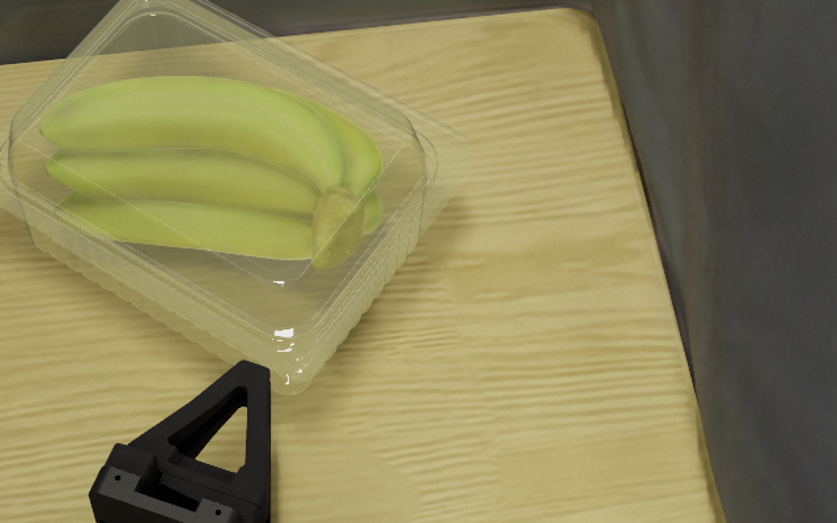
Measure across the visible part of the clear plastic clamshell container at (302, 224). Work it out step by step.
Actual span ≈ 19.4 cm
Edge pixels: (52, 71), (392, 277)
Apparent span = √((392 − 52)² + (277 − 71)²) = 398 px
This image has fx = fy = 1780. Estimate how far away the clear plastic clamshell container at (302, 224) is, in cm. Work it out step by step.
Distance = focal length × actual span ÷ apparent span = 1780 × 19.4 ÷ 398 = 86.8 cm
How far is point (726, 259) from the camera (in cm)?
70.2
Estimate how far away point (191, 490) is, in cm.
76.2
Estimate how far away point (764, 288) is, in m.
0.658
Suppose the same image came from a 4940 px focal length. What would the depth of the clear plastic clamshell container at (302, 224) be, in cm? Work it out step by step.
Distance = focal length × actual span ÷ apparent span = 4940 × 19.4 ÷ 398 = 240.8 cm
